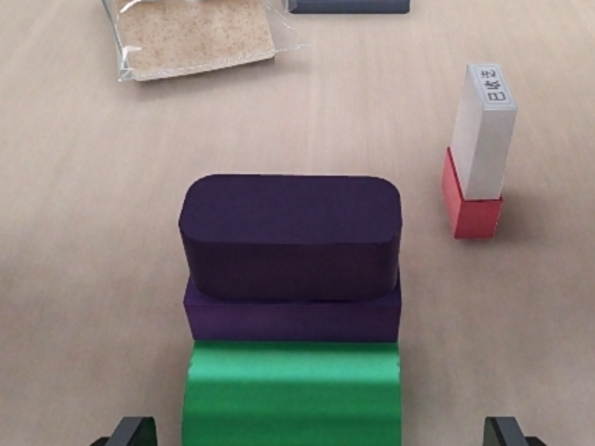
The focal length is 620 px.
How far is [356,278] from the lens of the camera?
0.550 ft

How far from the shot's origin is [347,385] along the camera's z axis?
17.6 centimetres

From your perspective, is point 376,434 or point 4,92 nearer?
point 376,434

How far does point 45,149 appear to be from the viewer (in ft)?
1.077

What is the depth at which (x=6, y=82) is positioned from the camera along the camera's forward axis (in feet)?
1.236

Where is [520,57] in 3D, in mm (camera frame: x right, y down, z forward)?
(139, -103, 383)

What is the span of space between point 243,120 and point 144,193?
0.238ft

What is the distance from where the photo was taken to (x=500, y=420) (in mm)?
148

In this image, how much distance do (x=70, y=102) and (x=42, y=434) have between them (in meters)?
0.206

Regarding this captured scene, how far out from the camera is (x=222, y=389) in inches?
6.98

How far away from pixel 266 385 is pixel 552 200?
178mm

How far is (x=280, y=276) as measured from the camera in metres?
0.169

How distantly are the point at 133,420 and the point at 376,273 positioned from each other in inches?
2.86

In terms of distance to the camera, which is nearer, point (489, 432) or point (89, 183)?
point (489, 432)

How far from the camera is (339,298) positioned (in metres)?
0.174

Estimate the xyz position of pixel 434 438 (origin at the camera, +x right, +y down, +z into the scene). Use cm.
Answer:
(4.6, 7.2, 20.1)

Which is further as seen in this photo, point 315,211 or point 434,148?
point 434,148
